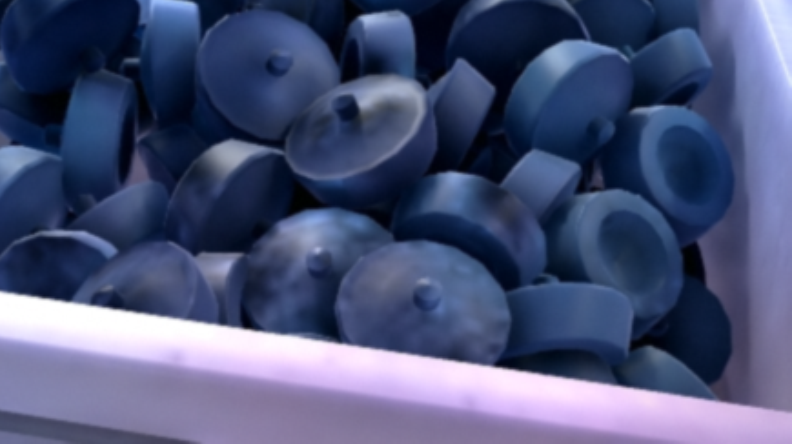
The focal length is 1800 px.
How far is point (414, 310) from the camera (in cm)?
29.1
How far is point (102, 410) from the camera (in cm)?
24.2
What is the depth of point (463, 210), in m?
0.309
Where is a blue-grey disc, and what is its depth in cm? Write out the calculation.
Location: (386, 151)
Edges: (312, 194), (421, 85)
Apparent size = √((421 - 312)² + (194 - 85)²) = 154 px
Physical size ≈ 2.8 cm
Distance = focal length · physical size / apparent size = 1800 · 2.8 / 154 = 32.7 cm
